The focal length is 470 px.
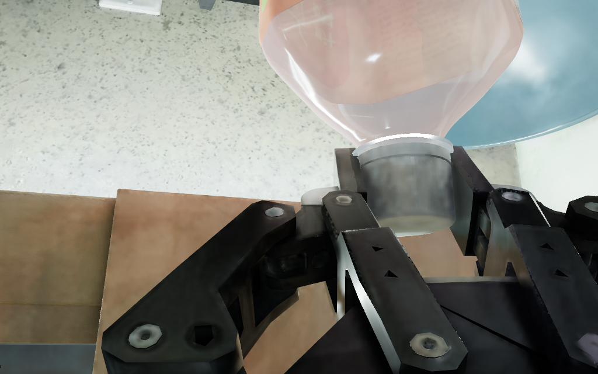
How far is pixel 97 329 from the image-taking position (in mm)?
208

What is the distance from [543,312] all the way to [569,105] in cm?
54.2

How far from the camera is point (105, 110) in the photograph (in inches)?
20.78

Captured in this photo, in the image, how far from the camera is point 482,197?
132mm

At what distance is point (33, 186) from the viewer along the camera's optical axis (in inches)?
19.07

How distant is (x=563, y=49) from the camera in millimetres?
528

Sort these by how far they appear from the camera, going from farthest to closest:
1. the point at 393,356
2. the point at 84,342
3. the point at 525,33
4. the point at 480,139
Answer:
1. the point at 480,139
2. the point at 525,33
3. the point at 84,342
4. the point at 393,356

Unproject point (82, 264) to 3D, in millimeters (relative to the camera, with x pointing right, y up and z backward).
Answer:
(-98, -35, -214)

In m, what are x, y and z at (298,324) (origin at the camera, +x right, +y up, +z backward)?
(0.000, -0.061, -0.209)

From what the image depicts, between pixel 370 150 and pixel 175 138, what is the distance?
0.42 m

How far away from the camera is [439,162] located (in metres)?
0.14

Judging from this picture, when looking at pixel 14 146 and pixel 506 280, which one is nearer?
pixel 506 280

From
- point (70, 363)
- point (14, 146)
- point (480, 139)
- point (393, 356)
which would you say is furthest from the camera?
point (480, 139)

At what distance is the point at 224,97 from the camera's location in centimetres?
56.7

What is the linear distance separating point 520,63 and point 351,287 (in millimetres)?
556

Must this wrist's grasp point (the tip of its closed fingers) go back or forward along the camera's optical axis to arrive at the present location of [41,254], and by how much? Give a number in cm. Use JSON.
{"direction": "forward", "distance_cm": 4.1}

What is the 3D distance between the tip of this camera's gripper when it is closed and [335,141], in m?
0.42

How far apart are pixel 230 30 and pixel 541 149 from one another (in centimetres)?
42.0

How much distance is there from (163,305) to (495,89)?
589 millimetres

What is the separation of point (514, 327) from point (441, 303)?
0.044 feet

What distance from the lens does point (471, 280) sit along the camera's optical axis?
99mm

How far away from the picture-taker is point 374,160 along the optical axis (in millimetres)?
148

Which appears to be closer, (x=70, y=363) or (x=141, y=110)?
(x=70, y=363)

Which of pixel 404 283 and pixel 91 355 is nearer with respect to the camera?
pixel 404 283

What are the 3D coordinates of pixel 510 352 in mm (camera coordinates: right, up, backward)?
(36, -28, -80)

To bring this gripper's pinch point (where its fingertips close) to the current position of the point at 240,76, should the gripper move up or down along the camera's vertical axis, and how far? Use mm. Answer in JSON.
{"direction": "up", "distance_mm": 130}

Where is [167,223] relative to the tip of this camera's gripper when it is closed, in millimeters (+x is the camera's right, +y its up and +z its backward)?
(-93, -21, -40)
